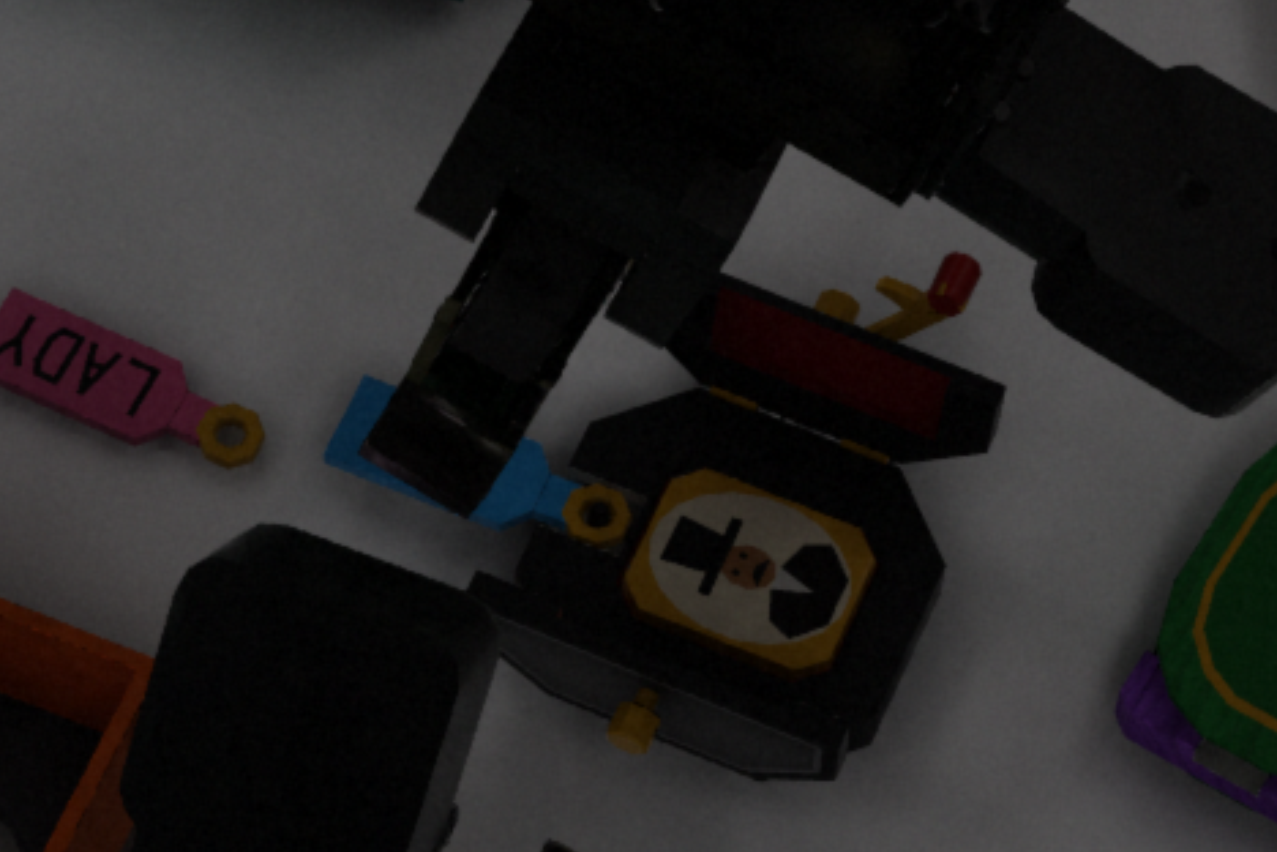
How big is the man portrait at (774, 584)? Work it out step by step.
Real size ~ 4.8 cm
Opposite edges: (647, 532), (853, 616)
Apparent size = sqrt((853 - 647)**2 + (616 - 532)**2) = 222 px
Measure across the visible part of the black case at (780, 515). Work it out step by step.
Real size ~ 12.7 cm
Opposite edges: (608, 742), (976, 259)
Apparent size = sqrt((976 - 608)**2 + (742 - 259)**2) = 607 px
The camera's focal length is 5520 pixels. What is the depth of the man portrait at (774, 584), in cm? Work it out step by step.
Distance = focal length * real size / apparent size = 5520 * 4.8 / 222 = 119.4 cm
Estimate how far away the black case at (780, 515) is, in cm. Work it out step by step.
Distance = focal length * real size / apparent size = 5520 * 12.7 / 607 = 115.5 cm
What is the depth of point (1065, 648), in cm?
120.0
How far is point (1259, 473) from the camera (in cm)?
119.9
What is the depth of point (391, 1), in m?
1.273
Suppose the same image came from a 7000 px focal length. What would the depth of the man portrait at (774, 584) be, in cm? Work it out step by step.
Distance = focal length * real size / apparent size = 7000 * 4.8 / 222 = 151.4 cm
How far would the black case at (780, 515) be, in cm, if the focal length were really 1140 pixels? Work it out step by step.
Distance = focal length * real size / apparent size = 1140 * 12.7 / 607 = 23.9 cm
